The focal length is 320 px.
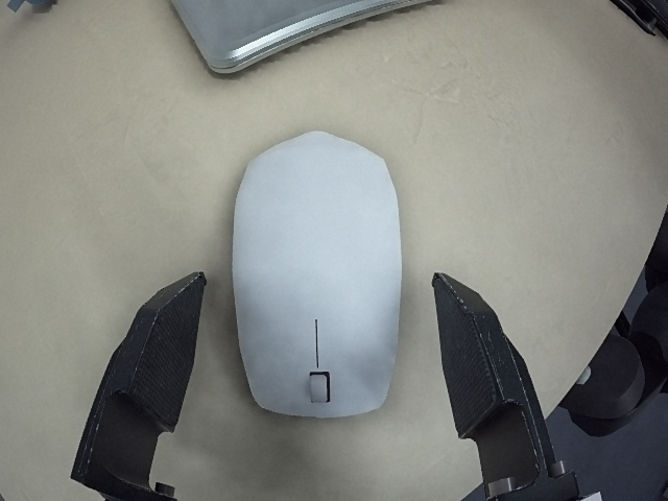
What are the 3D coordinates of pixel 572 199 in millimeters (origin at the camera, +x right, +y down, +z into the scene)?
(127, -27, 134)

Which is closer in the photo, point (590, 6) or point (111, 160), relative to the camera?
point (111, 160)

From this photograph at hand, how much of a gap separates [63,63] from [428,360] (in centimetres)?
30.1

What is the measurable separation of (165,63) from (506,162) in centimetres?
19.0

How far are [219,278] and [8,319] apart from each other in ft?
0.514

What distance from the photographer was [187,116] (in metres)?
0.135

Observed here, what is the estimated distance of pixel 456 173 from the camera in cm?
13.3

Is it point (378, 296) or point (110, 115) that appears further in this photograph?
point (110, 115)

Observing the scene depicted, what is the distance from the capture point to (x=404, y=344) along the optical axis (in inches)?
4.84

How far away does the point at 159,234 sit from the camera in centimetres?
12.7

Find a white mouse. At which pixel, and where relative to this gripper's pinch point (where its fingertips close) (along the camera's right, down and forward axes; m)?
(330, 228), offset (0.005, -0.017, -0.004)

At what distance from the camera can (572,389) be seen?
23.1cm

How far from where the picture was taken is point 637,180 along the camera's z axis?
0.452 ft

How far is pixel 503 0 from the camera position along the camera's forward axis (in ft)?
0.504

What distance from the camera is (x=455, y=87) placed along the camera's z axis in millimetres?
140

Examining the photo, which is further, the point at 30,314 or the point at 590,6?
the point at 590,6

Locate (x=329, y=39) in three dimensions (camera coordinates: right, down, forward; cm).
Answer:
(-0.2, -11.2, 14.2)

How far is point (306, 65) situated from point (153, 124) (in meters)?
0.083
